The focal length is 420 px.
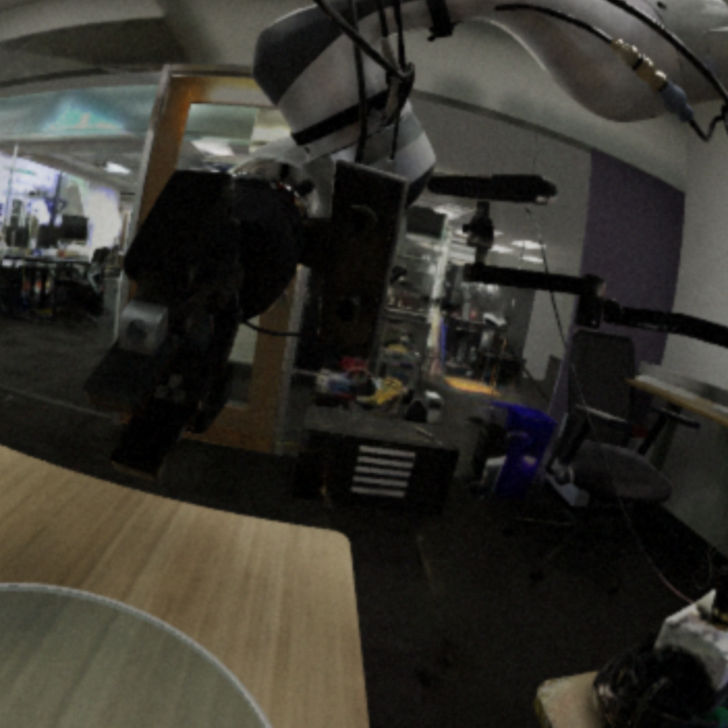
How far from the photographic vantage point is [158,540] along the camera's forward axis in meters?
0.299

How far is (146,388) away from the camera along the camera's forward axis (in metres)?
0.125

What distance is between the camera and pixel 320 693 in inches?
7.83

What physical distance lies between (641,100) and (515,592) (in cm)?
168.1

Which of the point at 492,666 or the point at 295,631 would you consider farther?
the point at 492,666

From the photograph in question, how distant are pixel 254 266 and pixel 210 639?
237 mm

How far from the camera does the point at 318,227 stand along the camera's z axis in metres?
0.258

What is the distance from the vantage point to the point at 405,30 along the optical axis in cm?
23.2

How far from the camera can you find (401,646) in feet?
3.618

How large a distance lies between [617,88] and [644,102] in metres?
0.027

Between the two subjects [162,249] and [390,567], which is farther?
[390,567]

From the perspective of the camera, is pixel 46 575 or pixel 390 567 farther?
pixel 390 567

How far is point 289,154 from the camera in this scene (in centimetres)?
30.4

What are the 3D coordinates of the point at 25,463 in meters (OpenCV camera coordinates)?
(-0.344, 0.109, 0.324)

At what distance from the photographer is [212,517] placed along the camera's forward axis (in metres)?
0.355

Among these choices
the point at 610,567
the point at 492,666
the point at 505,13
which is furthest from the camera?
the point at 610,567

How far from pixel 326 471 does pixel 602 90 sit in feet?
5.976

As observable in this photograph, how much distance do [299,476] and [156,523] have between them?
160.0cm

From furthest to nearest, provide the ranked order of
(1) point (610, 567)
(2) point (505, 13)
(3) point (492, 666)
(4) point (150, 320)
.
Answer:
(1) point (610, 567)
(3) point (492, 666)
(2) point (505, 13)
(4) point (150, 320)

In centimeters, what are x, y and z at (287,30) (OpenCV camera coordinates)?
(-4.6, -22.7, 21.9)

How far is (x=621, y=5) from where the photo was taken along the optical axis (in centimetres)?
13.2

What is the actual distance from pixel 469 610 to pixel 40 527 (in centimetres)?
145.0

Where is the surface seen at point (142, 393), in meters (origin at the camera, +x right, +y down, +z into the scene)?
(-0.071, 0.010, 0.122)
